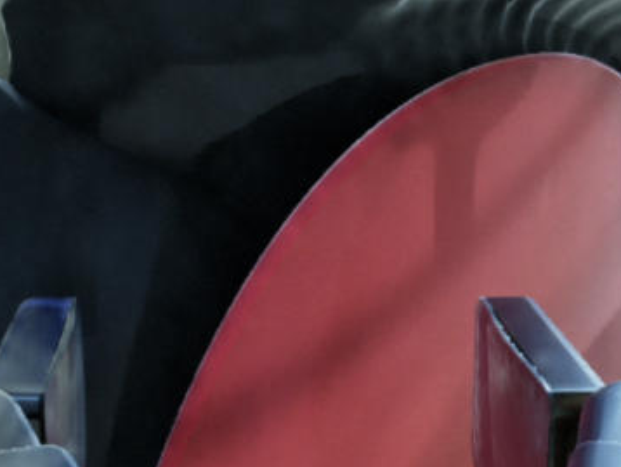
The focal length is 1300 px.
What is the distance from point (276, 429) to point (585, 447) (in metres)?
0.076

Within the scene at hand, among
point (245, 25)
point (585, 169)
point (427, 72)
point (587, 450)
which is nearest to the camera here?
point (587, 450)

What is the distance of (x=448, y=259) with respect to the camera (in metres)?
0.192

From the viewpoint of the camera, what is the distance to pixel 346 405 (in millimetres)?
176

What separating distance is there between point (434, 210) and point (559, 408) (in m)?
0.065

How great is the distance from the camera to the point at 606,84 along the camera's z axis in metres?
0.231

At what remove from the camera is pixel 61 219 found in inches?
7.08

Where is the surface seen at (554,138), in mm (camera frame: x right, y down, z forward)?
(40, -16, 216)

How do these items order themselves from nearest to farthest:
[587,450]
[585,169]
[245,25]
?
[587,450], [245,25], [585,169]

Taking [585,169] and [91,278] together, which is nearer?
[91,278]

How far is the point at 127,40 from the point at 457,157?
5.0 centimetres

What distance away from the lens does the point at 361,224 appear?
17.0cm

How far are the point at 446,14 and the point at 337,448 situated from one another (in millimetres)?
66

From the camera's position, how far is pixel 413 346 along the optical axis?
0.618ft

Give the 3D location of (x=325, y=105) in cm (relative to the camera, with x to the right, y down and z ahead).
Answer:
(0.2, -1.8, 18.3)

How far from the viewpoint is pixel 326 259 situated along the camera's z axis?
16.5 cm

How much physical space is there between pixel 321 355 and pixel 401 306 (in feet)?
0.062

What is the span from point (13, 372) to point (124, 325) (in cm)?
5.4

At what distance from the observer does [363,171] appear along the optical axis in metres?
0.168

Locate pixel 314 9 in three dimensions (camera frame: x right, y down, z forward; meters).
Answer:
(0.001, -0.029, 0.170)

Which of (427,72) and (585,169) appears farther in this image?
(585,169)

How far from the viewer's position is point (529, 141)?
0.681ft
